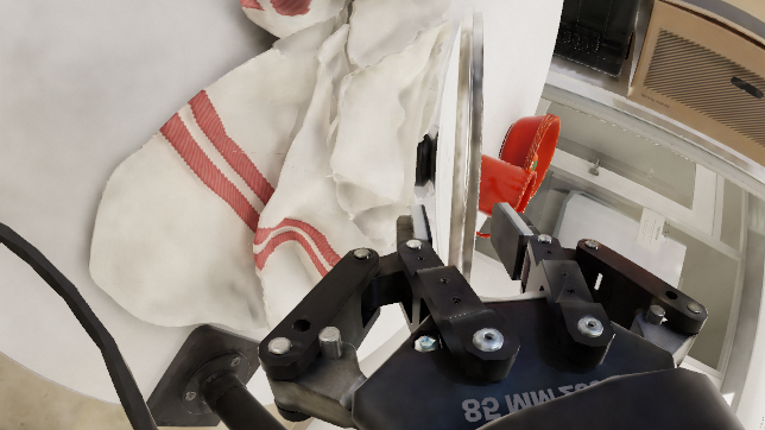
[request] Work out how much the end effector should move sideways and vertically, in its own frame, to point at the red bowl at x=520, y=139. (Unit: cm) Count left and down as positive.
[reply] -17.8, 3.2
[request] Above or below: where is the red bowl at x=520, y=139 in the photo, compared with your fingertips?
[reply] above
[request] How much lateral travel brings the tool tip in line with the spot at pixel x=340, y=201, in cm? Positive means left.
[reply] 6.1
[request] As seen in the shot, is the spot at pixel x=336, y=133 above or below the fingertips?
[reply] above
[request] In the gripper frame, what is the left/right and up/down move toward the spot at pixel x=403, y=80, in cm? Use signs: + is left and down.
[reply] 2.7, -6.5
